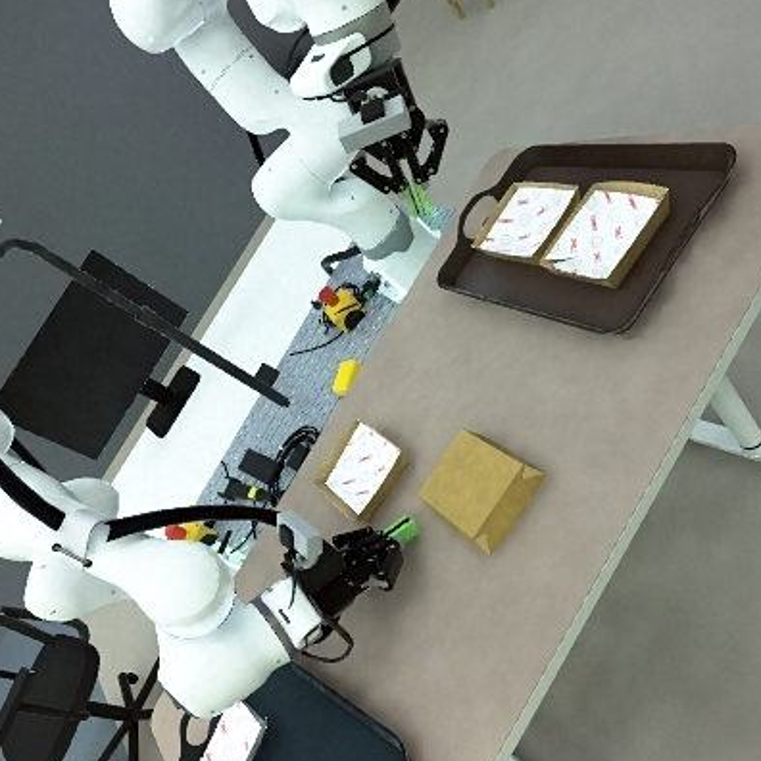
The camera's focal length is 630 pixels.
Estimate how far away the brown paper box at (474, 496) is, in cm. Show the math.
True span ~ 12.5 cm
Endpoints: (452, 530), (507, 449)
Span in pixels = sqrt((507 - 452)**2 + (530 - 449)**2) = 98 px
Distance = focal length * true span / span in pixels = 630 * 12.5 / 98 = 80.4 cm
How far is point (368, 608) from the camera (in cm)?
86.9
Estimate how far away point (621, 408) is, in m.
0.747
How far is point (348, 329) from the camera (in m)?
1.453
